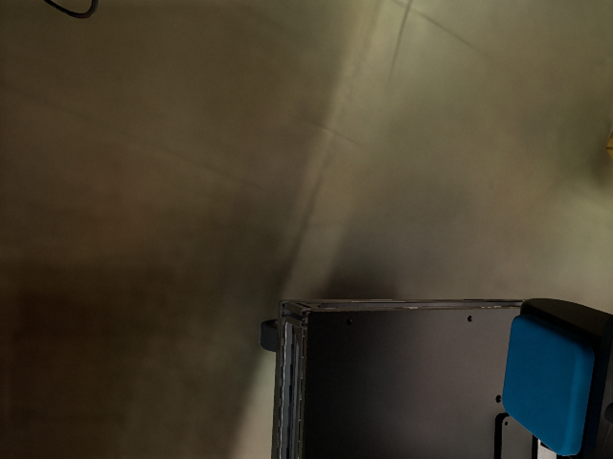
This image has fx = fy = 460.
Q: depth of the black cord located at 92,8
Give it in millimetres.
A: 342
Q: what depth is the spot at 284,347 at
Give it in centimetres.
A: 71.2
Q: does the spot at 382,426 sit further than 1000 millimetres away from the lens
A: nope
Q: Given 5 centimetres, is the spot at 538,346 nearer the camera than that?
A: nope
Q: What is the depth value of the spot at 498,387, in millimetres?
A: 756
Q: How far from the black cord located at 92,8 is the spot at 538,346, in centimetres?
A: 37.9
